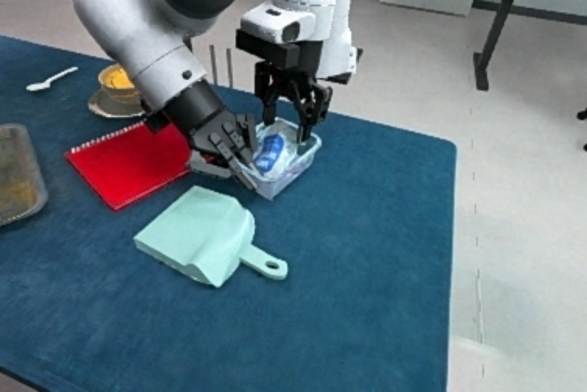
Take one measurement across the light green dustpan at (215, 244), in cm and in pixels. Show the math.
True size ≈ 12.0 cm
Edge pixels: (196, 279), (239, 203)
Size in pixels = √((239 - 196)² + (279 - 203)²) = 87 px
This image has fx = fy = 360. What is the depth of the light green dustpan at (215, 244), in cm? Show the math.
Depth = focal length · true size / size in pixels = 360 · 12.0 / 87 = 49.7 cm
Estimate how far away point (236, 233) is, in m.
0.484
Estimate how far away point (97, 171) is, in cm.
57.6
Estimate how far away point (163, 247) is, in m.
0.467
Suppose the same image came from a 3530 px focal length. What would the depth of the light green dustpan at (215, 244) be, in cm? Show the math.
Depth = focal length · true size / size in pixels = 3530 · 12.0 / 87 = 486.9 cm
